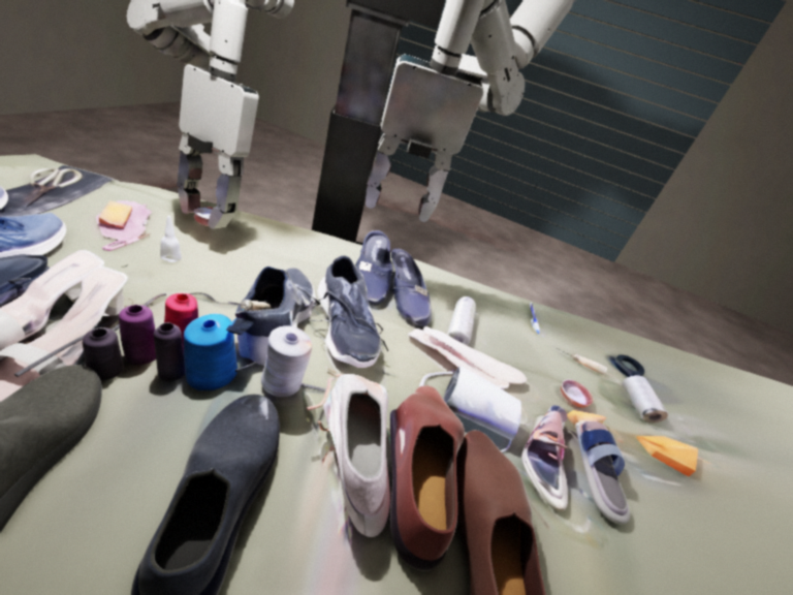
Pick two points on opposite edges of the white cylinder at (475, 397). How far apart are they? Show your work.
Actual size ~ 14.1 cm
Edges: (448, 384), (520, 420)
Size in pixels = sqrt((520 - 448)**2 + (420 - 384)**2) = 80 px
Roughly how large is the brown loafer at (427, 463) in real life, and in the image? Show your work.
Actual size ~ 25.3 cm
Edges: (427, 385), (427, 571)
Size in pixels = 571 - 385 = 186 px
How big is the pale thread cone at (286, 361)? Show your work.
Actual size ~ 10.7 cm
Edges: (280, 396), (293, 327)
Size in pixels = sqrt((293 - 280)**2 + (396 - 327)**2) = 70 px
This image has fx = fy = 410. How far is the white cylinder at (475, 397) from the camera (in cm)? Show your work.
Distance = focal length * actual size / size in pixels = 410 * 14.1 / 80 = 72.3 cm
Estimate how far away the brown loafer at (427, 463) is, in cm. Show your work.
Distance = focal length * actual size / size in pixels = 410 * 25.3 / 186 = 55.8 cm
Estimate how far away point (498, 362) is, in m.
0.837
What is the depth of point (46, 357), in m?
0.528
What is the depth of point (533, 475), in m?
0.624
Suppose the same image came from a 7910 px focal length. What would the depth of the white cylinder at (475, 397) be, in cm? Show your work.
Distance = focal length * actual size / size in pixels = 7910 * 14.1 / 80 = 1394.1 cm
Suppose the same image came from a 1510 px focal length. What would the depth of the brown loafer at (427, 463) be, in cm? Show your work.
Distance = focal length * actual size / size in pixels = 1510 * 25.3 / 186 = 205.4 cm
